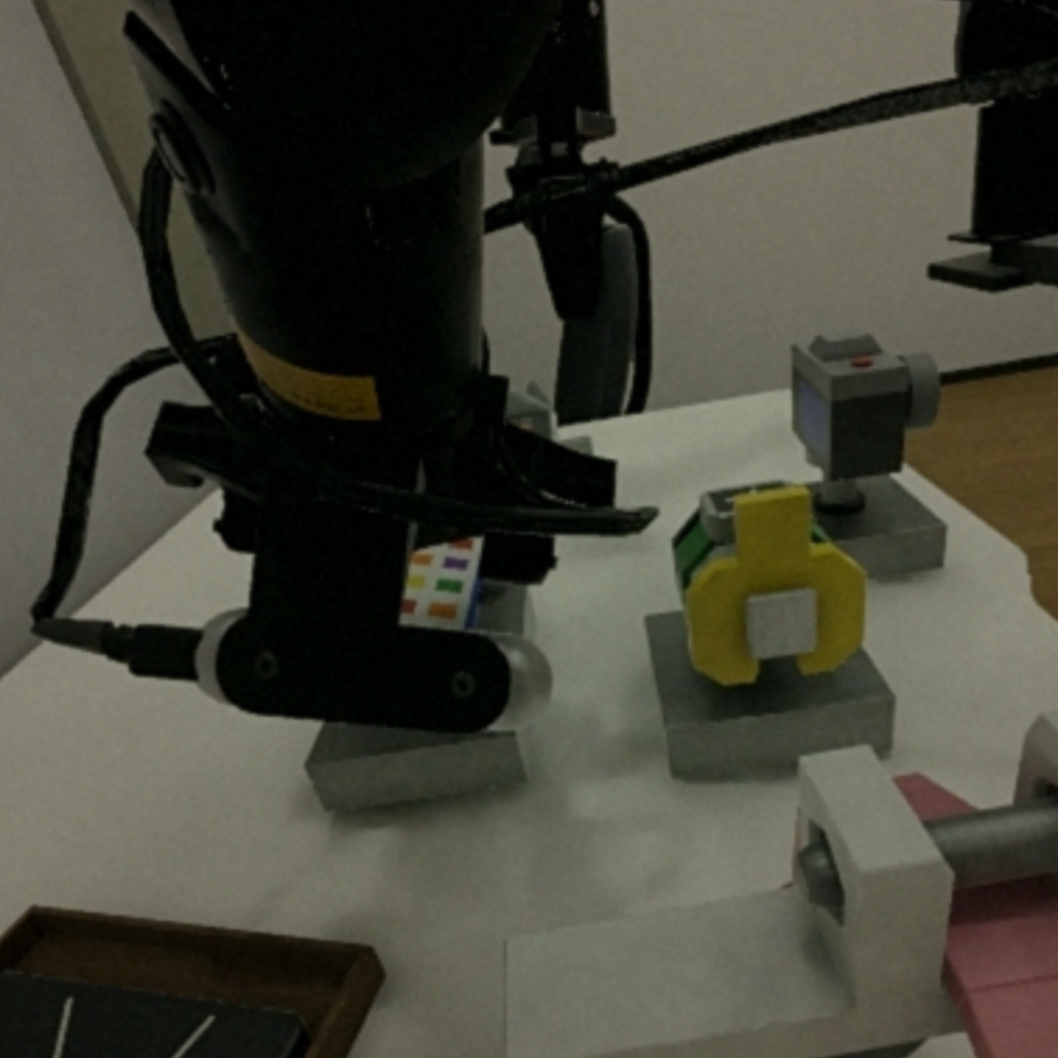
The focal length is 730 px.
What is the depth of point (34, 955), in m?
0.251
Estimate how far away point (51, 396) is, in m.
0.582
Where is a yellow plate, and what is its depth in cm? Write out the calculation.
Location: (832, 577)
Edge pixels: (686, 596), (864, 571)
Size in the image = √((864 − 686)² + (596 − 571)²) = 180 px
Actual size ≈ 5.7 cm
Depth = focal length × actual size ÷ size in the image = 730 × 5.7 ÷ 180 = 23.1 cm
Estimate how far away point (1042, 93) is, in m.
0.494
